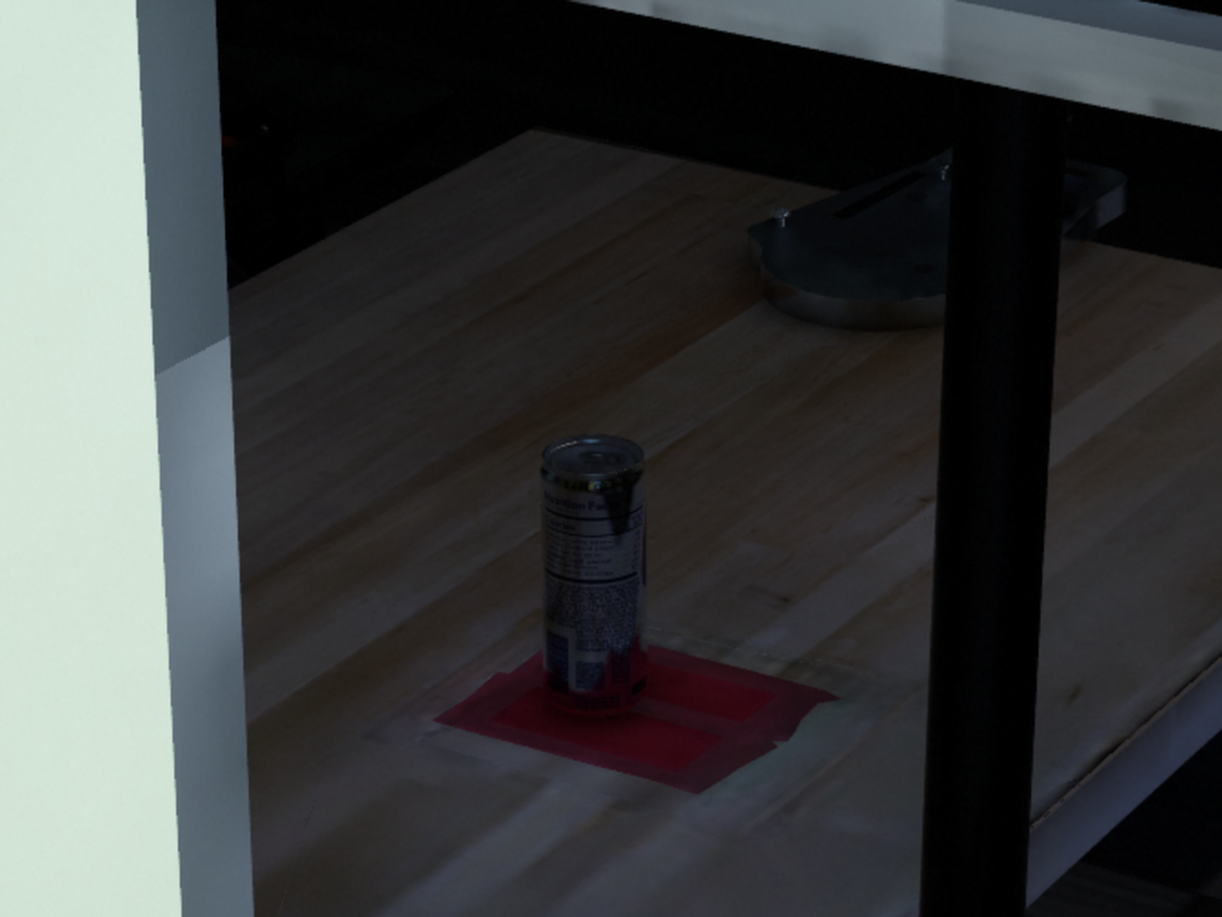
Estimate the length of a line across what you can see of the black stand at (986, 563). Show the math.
Real span ≈ 3.5 cm
Endpoints: (933, 561), (1041, 567)
Span in the image = √((1041 - 933)² + (567 - 561)²) = 108 px
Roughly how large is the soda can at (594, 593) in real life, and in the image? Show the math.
Real span ≈ 14.2 cm
Endpoints: (592, 434), (596, 717)
Span in the image = √((596 - 592)² + (717 - 434)²) = 283 px
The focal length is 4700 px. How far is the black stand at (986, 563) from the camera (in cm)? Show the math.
Distance from the camera = focal length × real span / span in the image = 4700 × 3.5 / 108 = 152.3 cm
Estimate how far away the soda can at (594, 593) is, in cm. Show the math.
Distance from the camera = focal length × real span / span in the image = 4700 × 14.2 / 283 = 235.8 cm
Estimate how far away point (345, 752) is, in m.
2.338
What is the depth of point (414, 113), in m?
3.136
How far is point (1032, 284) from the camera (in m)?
1.483
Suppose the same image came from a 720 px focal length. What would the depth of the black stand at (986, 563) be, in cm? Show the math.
Distance from the camera = focal length × real span / span in the image = 720 × 3.5 / 108 = 23.3 cm
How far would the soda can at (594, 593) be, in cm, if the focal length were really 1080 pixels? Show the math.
Distance from the camera = focal length × real span / span in the image = 1080 × 14.2 / 283 = 54.2 cm
